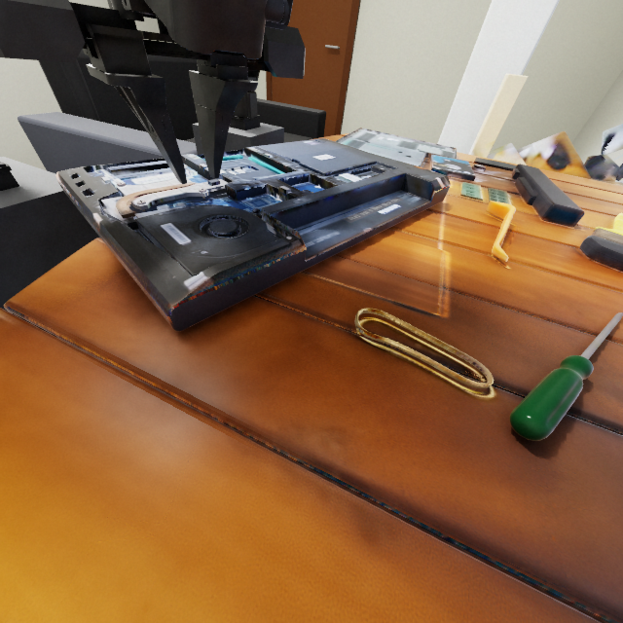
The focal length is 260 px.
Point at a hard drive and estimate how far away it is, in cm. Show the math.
Position in the image: (458, 166)
Edges: (430, 163), (472, 171)
Span in pixels = sqrt((472 - 430)**2 + (171 - 163)**2) = 43 px
Actual span ~ 7.1 cm
Distance = focal length * actual span / span in pixels = 260 * 7.1 / 43 = 42.9 cm
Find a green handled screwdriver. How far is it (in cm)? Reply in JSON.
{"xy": [529, 423], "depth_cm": 11.6}
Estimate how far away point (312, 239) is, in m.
0.217
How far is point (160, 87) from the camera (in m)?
0.157
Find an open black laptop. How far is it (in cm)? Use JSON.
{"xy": [314, 201], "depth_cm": 22.7}
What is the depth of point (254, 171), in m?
0.303
